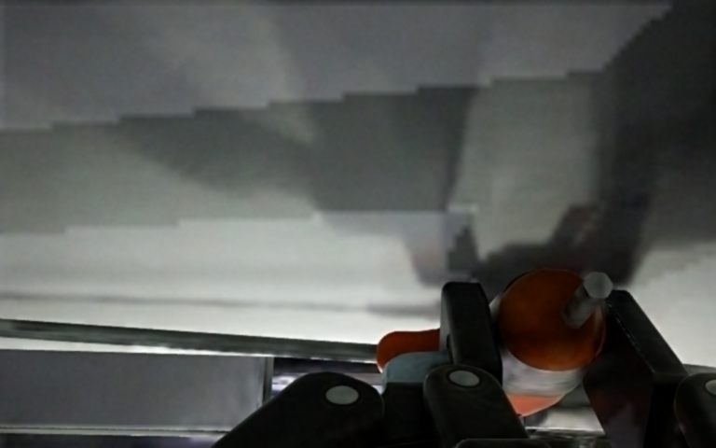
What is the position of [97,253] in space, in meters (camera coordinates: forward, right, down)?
(0.161, -0.050, 0.006)

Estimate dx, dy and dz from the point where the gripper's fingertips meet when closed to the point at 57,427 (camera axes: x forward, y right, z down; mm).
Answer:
(632, -324, 174)

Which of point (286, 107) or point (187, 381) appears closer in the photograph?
point (286, 107)

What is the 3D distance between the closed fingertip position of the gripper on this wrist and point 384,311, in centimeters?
3.8

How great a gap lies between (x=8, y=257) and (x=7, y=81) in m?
0.08

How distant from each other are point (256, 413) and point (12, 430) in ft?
2.60

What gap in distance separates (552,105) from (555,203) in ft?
0.10

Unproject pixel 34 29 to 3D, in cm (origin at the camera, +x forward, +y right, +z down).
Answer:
(8.7, -3.3, -2.0)

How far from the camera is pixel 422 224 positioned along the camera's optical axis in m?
0.14

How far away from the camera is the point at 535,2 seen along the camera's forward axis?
7.8 cm

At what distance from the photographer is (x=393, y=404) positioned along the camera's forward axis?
0.13m

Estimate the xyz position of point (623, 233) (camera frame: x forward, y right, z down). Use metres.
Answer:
(0.137, 0.044, 0.002)

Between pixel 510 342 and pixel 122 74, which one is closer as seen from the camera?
pixel 122 74

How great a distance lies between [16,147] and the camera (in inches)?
4.53

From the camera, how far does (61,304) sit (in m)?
0.20

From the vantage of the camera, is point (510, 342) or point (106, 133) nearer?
point (106, 133)

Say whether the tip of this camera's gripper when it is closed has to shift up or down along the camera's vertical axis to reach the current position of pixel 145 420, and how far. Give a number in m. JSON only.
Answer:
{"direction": "down", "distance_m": 0.160}

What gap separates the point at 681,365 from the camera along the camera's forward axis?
13.5 centimetres

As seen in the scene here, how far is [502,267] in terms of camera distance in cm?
15.8

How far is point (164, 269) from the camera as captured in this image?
16.9cm

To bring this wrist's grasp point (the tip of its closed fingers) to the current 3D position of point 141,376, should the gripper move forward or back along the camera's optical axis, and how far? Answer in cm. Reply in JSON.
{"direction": "forward", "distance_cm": 61.4}

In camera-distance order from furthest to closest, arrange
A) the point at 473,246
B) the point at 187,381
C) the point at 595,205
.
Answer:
the point at 187,381 → the point at 473,246 → the point at 595,205

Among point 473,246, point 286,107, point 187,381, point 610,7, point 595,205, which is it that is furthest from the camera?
point 187,381

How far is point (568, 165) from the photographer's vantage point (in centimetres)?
11.3

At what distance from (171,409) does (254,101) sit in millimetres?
712

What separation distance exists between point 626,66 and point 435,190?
0.04m

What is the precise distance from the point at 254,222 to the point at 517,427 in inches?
2.19
